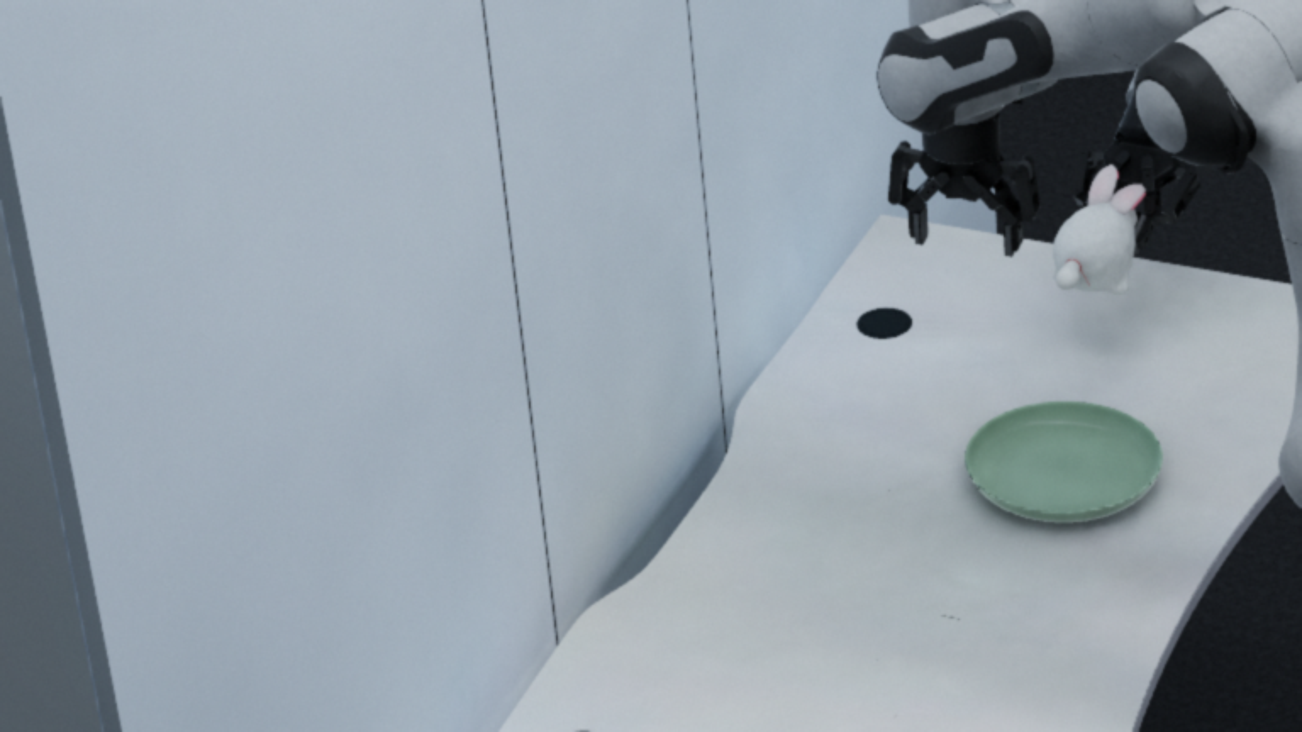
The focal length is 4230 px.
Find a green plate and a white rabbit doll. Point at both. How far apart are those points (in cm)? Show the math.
Green plate: at (1106, 468), depth ≈ 433.1 cm
White rabbit doll: at (1084, 265), depth ≈ 439.6 cm
Offset across the image ≈ 21.0 cm
Depth offset = 439.6 - 433.1 = 6.5 cm
Distance = √(offset across the image² + depth offset²) = √(21.0² + 6.5²) = 22.0 cm
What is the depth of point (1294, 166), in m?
3.508
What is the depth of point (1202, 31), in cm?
354.8
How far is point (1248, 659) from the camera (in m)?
5.281
